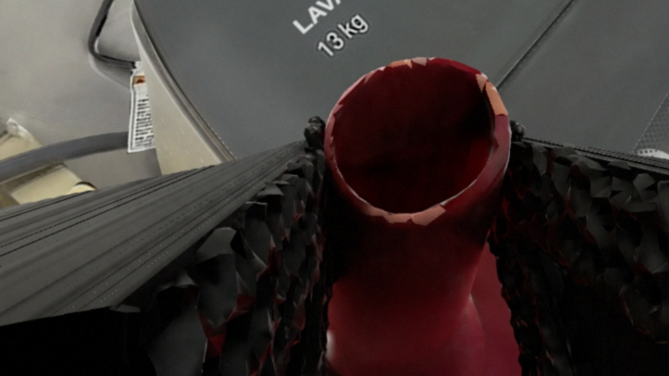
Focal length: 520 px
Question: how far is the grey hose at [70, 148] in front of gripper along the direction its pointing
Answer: That'd be 10.6 in.

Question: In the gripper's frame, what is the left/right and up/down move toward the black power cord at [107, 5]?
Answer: Shift 7.3 in to the left and 1.4 in down.

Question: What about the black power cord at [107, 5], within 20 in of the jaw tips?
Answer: yes

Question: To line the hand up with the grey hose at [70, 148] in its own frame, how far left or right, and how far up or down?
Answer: To line the gripper up with the grey hose at [70, 148] in its own frame, it should move 8.6 in to the left and 5.3 in down.

